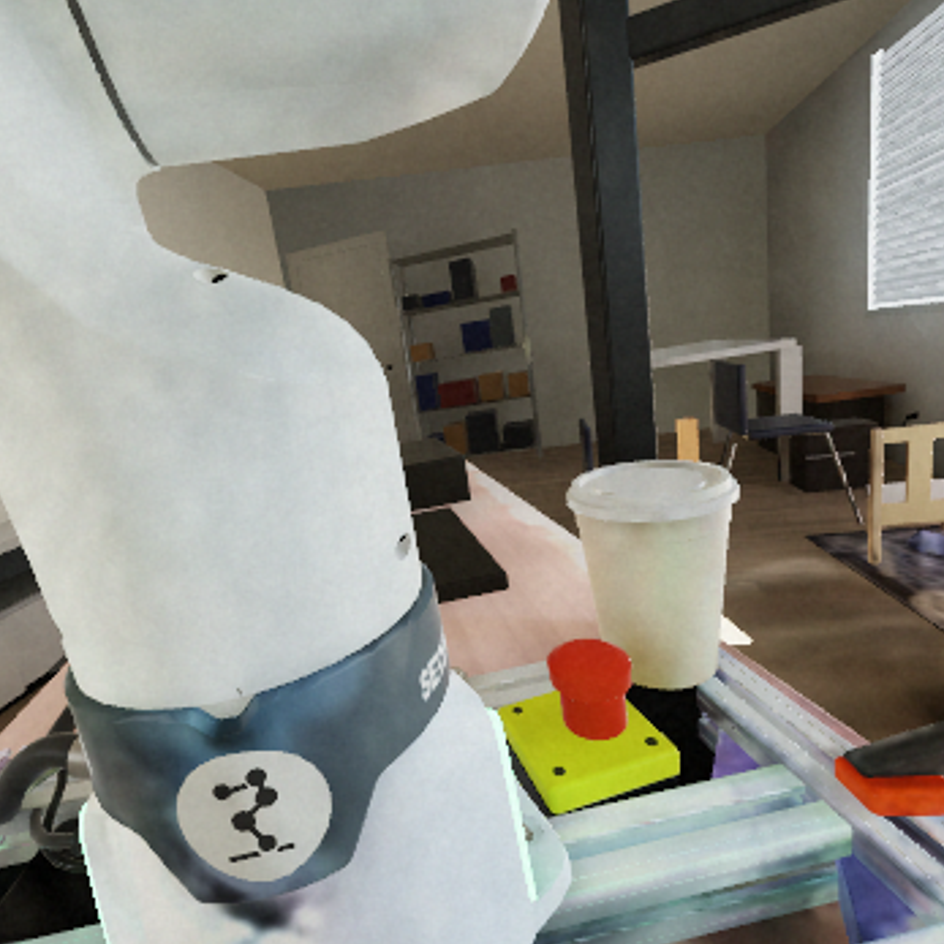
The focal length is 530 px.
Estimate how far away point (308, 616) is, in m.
0.129
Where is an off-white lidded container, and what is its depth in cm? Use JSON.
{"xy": [662, 578], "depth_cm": 28.2}
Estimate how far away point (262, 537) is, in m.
0.122
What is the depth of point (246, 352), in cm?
11.6
